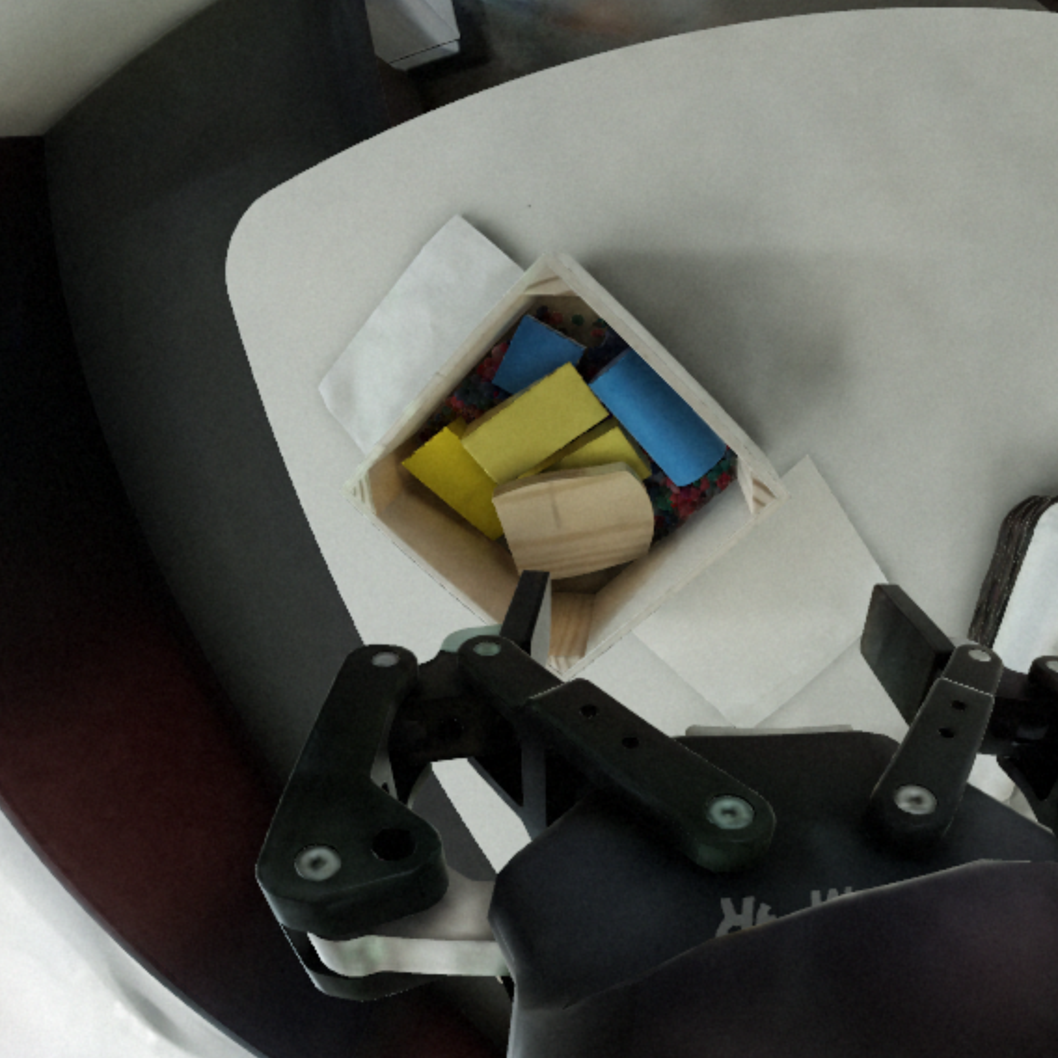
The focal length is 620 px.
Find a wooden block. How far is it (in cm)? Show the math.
Position in the image: (567, 520)
Edges: (506, 537), (649, 501)
Size in the image = sqrt((649 - 506)^2 + (537 - 501)^2) = 147 px
True size: about 6.8 cm
Depth = focal length * true size / size in the image = 620 * 6.8 / 147 = 28.7 cm
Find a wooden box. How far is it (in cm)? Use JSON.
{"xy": [604, 595], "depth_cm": 30.9}
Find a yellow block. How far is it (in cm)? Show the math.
Position in the image: (537, 433)
Edges: (477, 461), (588, 385)
Size in the image = sqrt((588 - 477)^2 + (461 - 385)^2) = 135 px
True size: about 5.9 cm
Depth = focal length * true size / size in the image = 620 * 5.9 / 135 = 27.1 cm
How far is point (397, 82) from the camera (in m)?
0.736
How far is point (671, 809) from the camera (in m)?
0.069
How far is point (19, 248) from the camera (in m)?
0.440
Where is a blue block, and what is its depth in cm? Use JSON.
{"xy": [518, 371], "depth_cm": 26.1}
